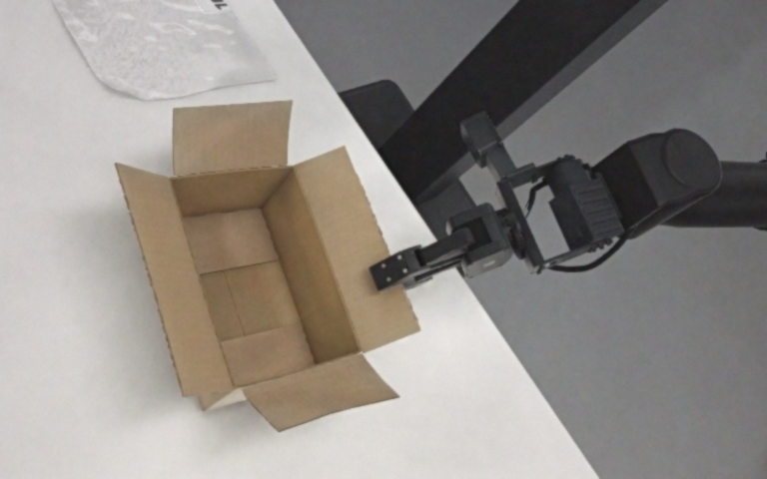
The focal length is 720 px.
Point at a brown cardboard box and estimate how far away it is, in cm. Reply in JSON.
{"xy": [258, 288], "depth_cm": 80.3}
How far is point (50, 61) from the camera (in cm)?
79.9
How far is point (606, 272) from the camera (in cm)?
240.8
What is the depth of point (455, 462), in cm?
84.0
